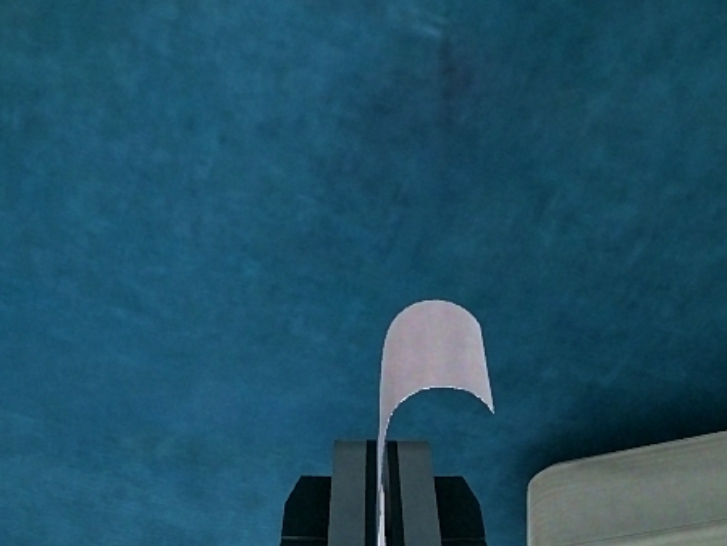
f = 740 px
* **the surface at (624, 457) ↔ the pink strip at pixel (440, 343) distance:** 190 millimetres.
* **the pink strip at pixel (440, 343) depth value:** 110 millimetres.
* **camera range to the surface at (335, 493):** 108 millimetres.
